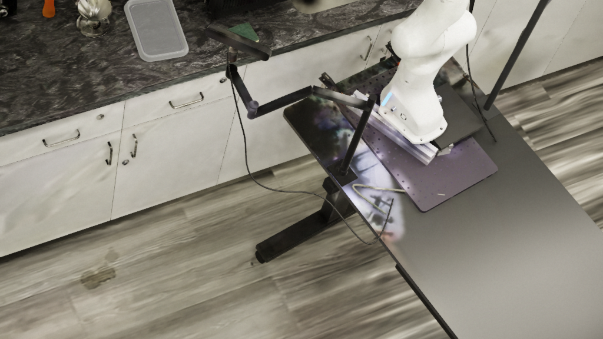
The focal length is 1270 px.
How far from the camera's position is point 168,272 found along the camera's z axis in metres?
4.357

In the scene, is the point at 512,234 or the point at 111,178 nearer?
the point at 512,234

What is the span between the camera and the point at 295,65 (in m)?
4.010

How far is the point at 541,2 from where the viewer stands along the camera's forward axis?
137.27 inches

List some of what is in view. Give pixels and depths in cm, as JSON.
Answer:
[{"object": "translucent plastic container lid", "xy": [167, 42], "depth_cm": 378.3}, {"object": "white cabinet door", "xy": [156, 163], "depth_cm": 411.9}]

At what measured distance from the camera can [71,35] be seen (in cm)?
373.4

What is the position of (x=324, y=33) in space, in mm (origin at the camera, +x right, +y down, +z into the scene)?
(70, -420, 3917)

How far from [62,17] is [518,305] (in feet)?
5.147

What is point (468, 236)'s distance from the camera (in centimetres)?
367.2

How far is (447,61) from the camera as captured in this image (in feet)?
13.124

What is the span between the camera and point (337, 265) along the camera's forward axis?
4496 mm

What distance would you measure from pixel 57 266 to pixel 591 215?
2001 mm

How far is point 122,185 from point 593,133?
6.452ft

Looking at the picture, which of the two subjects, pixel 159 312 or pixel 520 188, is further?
pixel 159 312

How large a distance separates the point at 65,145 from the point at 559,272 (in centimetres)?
149.2

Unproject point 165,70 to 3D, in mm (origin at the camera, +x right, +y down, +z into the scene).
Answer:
(-399, -291, 3730)

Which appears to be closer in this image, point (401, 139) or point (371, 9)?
point (401, 139)

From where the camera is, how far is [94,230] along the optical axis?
4.388 metres
